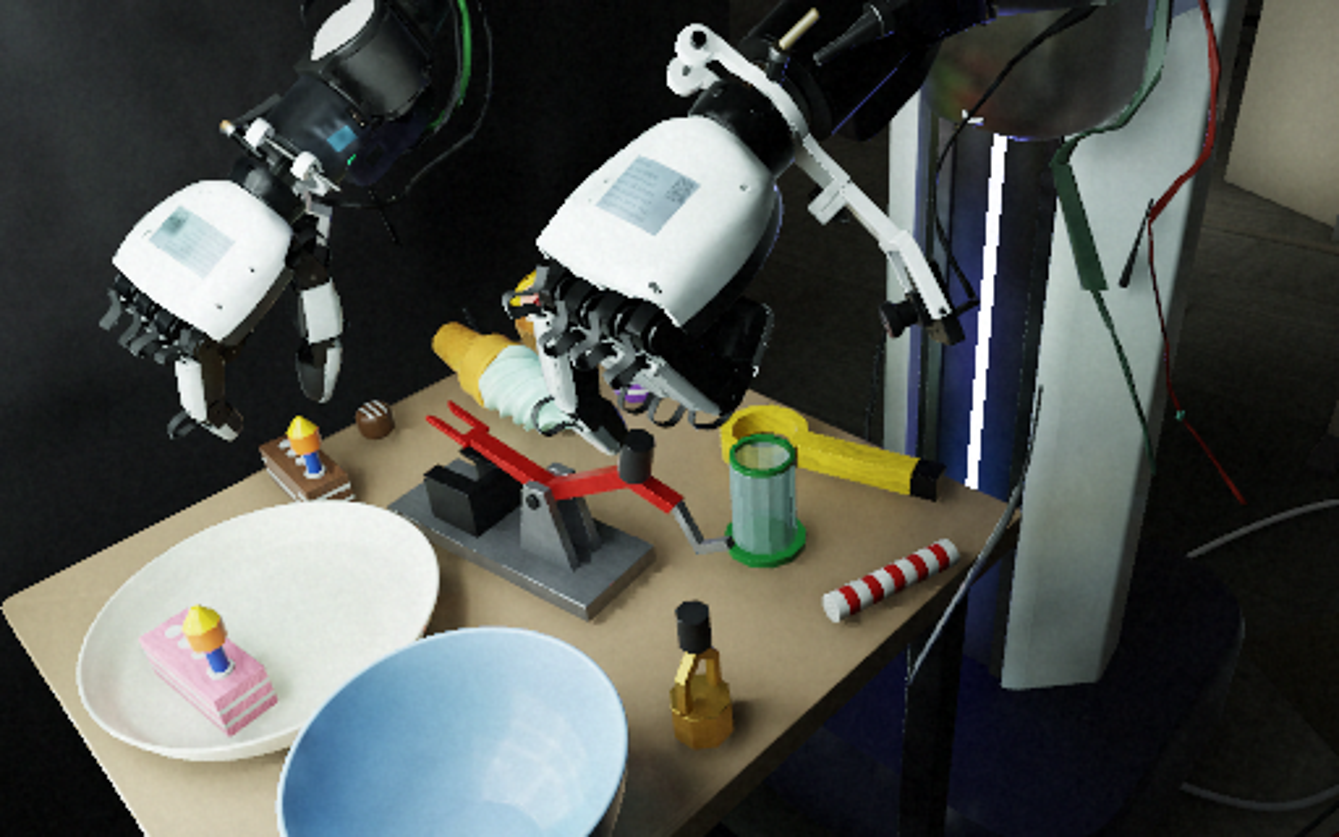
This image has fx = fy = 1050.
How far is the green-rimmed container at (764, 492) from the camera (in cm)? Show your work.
Actual span: about 8.0 cm
Opposite edges: (764, 434), (764, 567)
Apparent span = 567 - 434 = 133 px
Depth = focal length * actual span / apparent span = 1050 * 8.0 / 133 = 63.2 cm
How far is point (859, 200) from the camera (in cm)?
45.7
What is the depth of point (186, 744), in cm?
54.9
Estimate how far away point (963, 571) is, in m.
0.62
